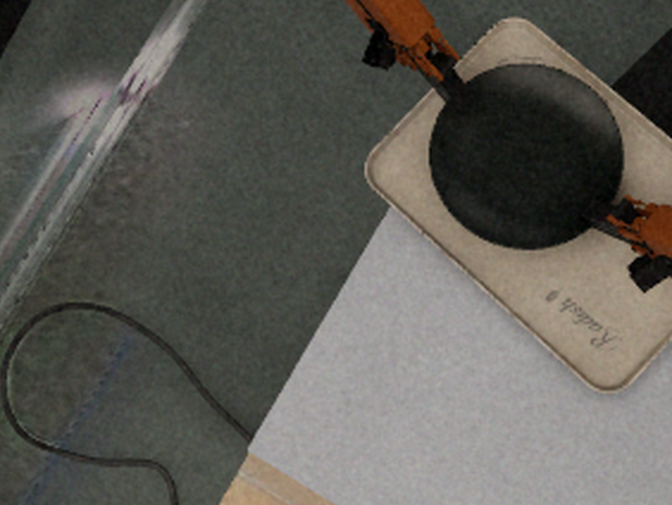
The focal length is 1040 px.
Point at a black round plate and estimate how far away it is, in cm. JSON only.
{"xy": [534, 175], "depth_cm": 113.0}
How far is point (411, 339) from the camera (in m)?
1.13
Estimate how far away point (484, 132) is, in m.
1.14
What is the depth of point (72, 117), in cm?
188.3
